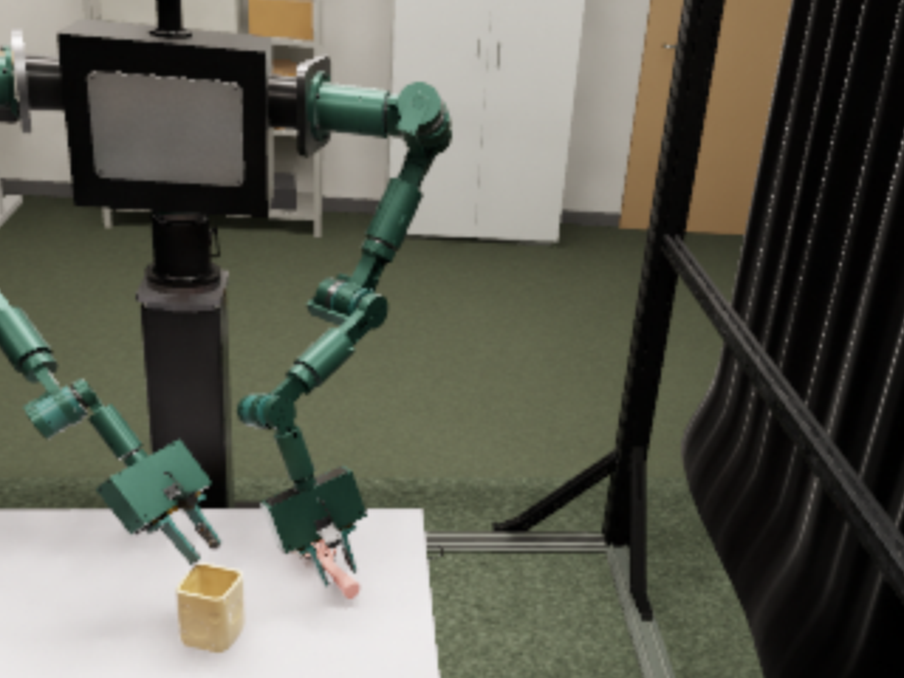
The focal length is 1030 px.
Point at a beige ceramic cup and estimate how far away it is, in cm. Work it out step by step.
Pixel: (216, 594)
Opposite edges: (210, 565), (210, 651)
Apparent size = 651 - 565 = 86 px
Actual size ≈ 13.4 cm
Depth = focal length · actual size / apparent size = 1030 · 13.4 / 86 = 160.5 cm
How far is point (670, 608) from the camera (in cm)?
287.4
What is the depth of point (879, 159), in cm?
237.4
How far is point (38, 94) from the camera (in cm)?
169.6
